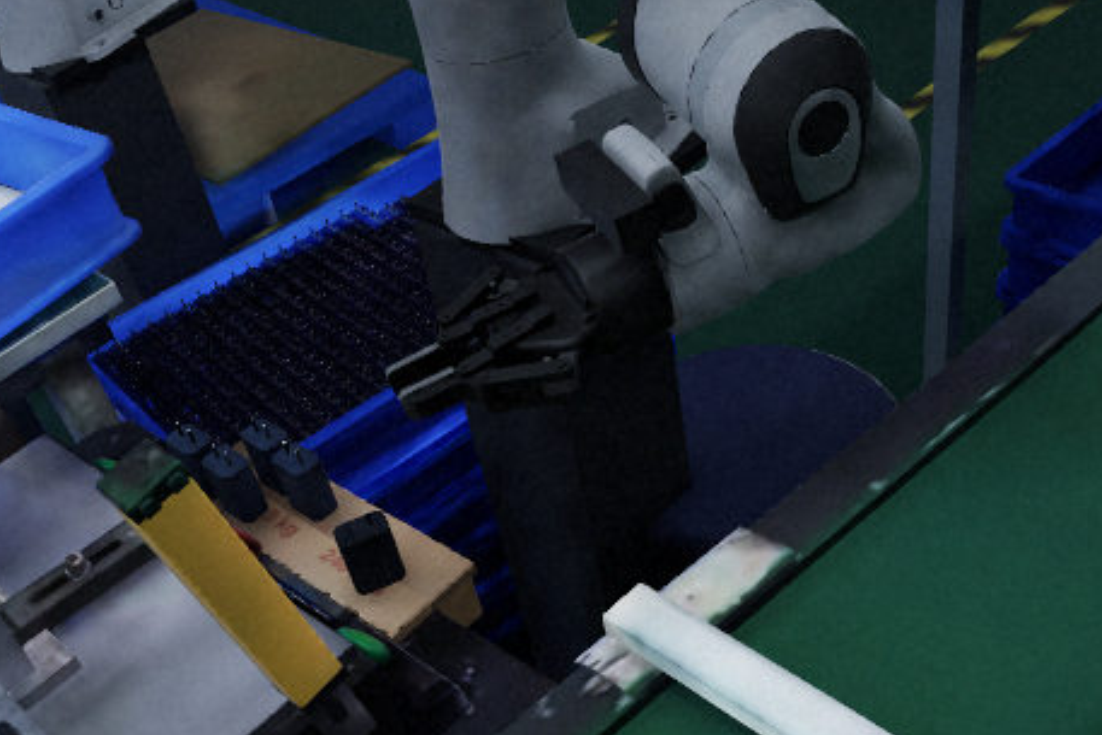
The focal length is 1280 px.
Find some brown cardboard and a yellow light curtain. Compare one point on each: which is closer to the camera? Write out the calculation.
Brown cardboard: pixel (425, 577), depth ≈ 87.1 cm
Yellow light curtain: pixel (290, 654), depth ≈ 63.9 cm
Depths: 63.9 < 87.1
Answer: yellow light curtain
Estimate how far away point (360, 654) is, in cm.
74.2
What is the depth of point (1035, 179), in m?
1.737
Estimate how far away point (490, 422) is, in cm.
117.1
